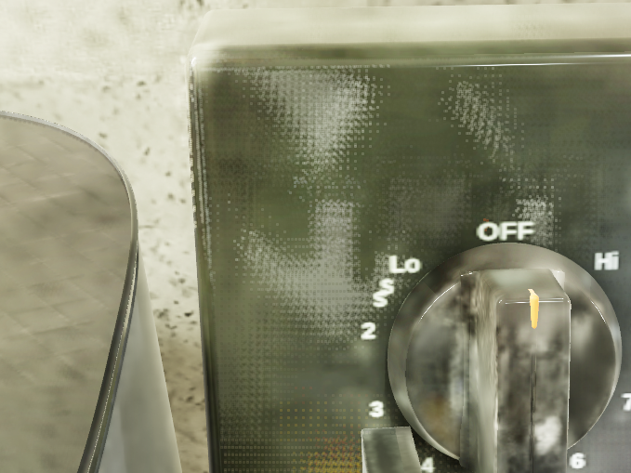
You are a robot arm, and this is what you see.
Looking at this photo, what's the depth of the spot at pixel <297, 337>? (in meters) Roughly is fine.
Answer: 0.24 m
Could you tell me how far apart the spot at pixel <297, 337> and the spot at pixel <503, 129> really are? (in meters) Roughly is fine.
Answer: 0.07 m
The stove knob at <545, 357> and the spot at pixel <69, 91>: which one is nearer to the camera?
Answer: the stove knob at <545, 357>
